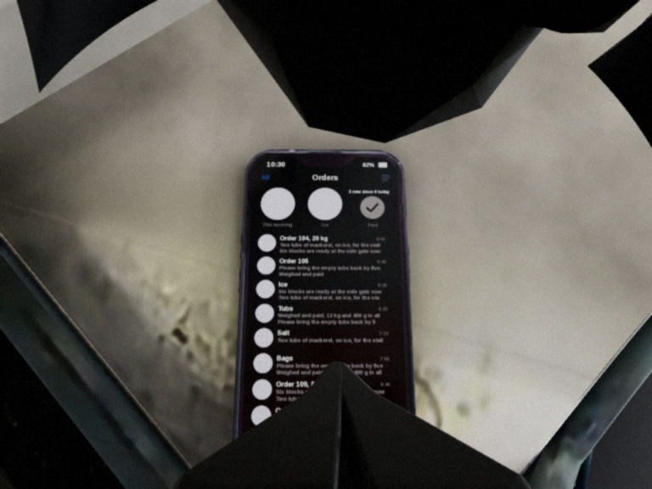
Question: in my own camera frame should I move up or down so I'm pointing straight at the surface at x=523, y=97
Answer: up

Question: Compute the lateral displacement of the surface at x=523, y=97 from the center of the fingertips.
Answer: right: 9.7 cm

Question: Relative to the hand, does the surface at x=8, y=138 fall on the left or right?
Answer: left

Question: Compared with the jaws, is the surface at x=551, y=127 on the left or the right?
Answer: right

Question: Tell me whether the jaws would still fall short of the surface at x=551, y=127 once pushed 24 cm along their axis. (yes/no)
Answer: no

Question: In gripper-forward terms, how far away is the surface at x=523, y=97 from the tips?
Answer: around 12.9 cm

